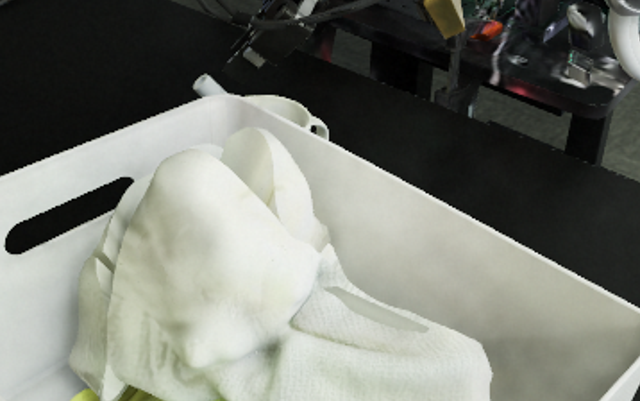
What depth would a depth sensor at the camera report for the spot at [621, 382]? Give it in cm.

Approximately 47.3 centimetres

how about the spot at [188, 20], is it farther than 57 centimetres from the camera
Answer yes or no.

Yes

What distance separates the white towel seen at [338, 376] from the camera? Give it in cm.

Approximately 57.4 centimetres

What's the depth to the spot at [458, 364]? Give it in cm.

Approximately 57.1 centimetres

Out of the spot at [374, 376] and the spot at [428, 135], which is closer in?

The spot at [374, 376]

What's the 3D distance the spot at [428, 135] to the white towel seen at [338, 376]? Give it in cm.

Approximately 47.6 centimetres

